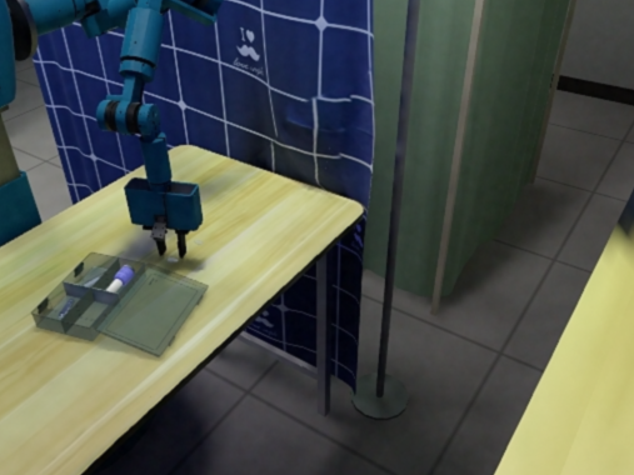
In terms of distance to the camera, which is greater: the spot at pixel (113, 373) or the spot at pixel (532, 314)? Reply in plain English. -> Of the spot at pixel (113, 373) and the spot at pixel (532, 314), the one with the larger depth is the spot at pixel (532, 314).
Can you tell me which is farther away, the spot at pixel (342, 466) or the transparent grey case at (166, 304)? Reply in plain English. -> Of the spot at pixel (342, 466) and the transparent grey case at (166, 304), the more remote from the camera is the spot at pixel (342, 466).
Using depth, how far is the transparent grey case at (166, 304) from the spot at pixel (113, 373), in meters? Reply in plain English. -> The 3D distance between the transparent grey case at (166, 304) and the spot at pixel (113, 373) comes to 0.17 metres.
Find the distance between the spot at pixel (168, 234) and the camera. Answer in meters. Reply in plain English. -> Seen from the camera, the spot at pixel (168, 234) lies at a depth of 1.39 metres.
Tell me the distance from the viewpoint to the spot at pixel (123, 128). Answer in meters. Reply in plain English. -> The spot at pixel (123, 128) has a depth from the camera of 1.11 metres.
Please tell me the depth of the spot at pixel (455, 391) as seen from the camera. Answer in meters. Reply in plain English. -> The z-distance from the camera to the spot at pixel (455, 391) is 1.97 metres.
